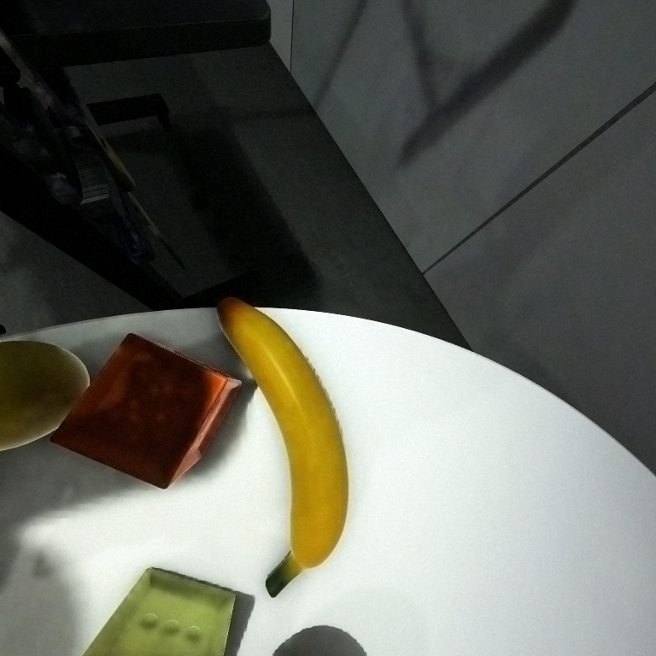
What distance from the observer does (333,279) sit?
3.390ft

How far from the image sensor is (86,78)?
102.4cm

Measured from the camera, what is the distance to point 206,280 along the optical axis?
92.4cm

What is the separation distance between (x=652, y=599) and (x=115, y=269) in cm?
77.5

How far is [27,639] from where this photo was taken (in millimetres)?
125

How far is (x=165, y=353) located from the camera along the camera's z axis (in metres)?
0.121

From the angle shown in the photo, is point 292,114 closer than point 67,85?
No

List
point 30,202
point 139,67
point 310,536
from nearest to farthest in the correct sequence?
point 310,536, point 30,202, point 139,67

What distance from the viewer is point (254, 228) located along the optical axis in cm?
101.6

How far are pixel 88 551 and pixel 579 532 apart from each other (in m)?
0.349

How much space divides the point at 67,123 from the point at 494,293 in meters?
1.040

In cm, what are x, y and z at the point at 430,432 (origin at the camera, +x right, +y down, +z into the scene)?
(8.1, 8.3, 19.5)

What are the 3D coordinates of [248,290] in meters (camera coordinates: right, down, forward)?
(-0.274, -0.129, 0.846)

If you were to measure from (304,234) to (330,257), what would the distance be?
0.152 m

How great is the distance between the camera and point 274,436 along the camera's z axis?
0.171m

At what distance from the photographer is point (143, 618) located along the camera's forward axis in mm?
117

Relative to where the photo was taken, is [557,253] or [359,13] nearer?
[557,253]
